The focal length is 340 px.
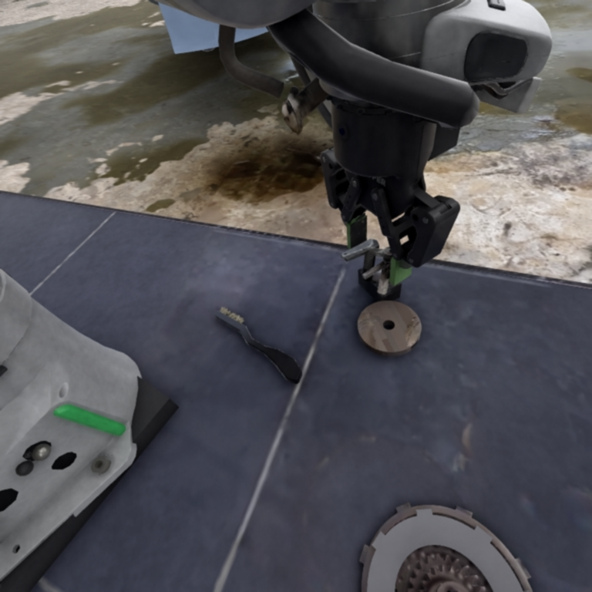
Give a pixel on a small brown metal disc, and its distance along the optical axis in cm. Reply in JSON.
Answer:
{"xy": [401, 341], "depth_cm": 34.2}

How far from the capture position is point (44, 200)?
65.5cm

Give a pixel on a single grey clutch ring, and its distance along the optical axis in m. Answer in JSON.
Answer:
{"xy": [388, 560], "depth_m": 0.240}

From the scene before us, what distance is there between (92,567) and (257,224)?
652 mm

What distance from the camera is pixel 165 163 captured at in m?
1.049

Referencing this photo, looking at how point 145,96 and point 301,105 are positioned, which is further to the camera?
point 145,96

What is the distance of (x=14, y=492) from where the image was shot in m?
0.295

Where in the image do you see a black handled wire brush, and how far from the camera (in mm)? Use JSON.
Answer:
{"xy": [285, 369], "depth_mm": 343}

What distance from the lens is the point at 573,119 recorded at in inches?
33.52

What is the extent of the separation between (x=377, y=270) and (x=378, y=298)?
0.148 feet

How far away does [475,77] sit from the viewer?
0.192 meters

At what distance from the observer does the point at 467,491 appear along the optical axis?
26.5 cm

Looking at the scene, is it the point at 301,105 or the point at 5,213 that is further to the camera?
the point at 301,105

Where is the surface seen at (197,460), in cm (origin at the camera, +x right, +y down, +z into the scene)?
(-8.9, 14.9, 31.0)

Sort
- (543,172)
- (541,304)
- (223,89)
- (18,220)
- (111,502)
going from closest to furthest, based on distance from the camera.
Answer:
(111,502) → (541,304) → (18,220) → (543,172) → (223,89)

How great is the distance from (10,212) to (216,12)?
721 millimetres

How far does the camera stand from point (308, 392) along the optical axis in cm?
33.4

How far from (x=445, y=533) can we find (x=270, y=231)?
637 mm

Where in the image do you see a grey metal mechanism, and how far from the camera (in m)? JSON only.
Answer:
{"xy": [368, 274], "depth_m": 0.346}

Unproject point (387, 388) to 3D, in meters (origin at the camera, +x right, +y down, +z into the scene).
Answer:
(0.086, 0.088, 0.325)

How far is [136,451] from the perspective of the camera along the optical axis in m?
0.315
